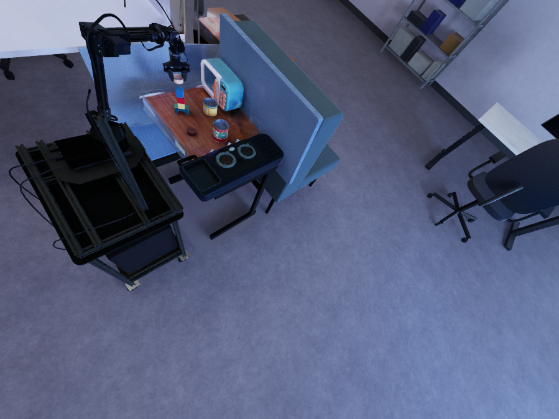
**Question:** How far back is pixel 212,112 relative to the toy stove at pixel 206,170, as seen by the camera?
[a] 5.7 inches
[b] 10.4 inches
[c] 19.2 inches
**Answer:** [a] 5.7 inches

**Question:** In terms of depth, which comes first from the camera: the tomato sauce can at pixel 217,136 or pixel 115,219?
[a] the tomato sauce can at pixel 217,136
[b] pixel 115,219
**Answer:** [b] pixel 115,219

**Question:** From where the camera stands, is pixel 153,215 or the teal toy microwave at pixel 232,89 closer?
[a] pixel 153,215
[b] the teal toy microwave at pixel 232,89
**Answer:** [a] pixel 153,215

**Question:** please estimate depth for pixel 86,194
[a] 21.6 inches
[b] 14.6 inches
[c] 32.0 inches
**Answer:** [c] 32.0 inches

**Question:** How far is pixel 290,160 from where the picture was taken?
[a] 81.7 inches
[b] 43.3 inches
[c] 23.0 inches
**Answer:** [b] 43.3 inches

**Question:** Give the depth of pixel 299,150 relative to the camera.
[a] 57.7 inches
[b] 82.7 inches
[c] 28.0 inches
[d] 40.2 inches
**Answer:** [d] 40.2 inches

